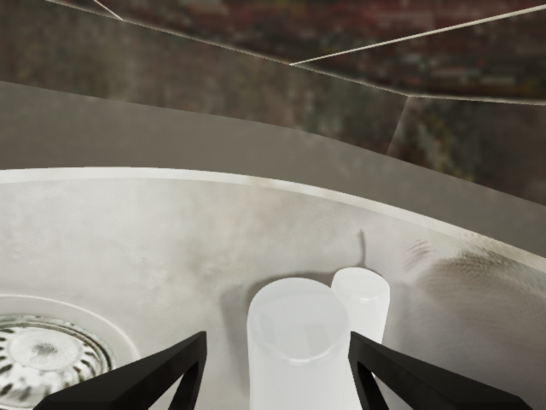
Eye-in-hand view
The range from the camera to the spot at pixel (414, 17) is 0.195 m.
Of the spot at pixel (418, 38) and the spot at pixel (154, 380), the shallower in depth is the spot at pixel (154, 380).
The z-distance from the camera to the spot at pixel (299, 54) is 0.448 m.
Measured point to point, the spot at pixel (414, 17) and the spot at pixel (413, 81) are 0.320 m apart.
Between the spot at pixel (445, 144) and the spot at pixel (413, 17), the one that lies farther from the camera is the spot at pixel (445, 144).
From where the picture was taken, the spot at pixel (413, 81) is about 0.467 m away.
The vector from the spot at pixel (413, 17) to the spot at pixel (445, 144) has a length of 0.466 m.
